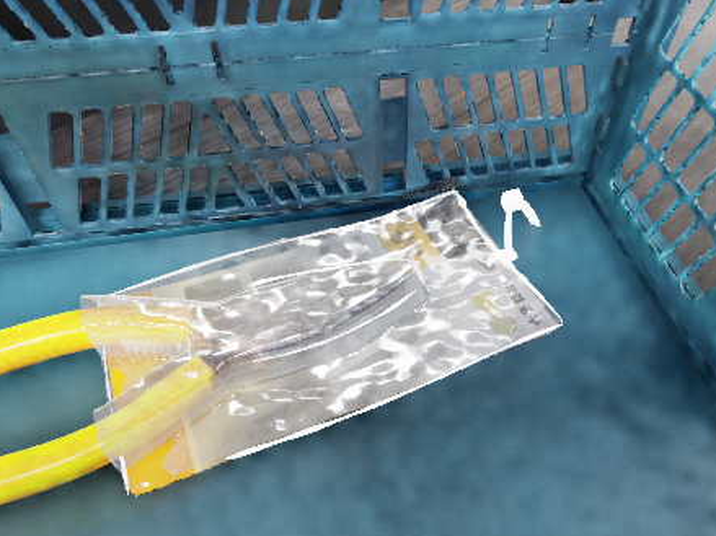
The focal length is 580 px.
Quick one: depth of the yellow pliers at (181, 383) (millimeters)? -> 160 mm.
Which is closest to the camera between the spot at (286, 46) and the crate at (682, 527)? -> The crate at (682, 527).
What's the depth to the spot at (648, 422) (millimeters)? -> 163 mm.
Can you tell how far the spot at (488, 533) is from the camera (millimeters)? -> 146 mm.
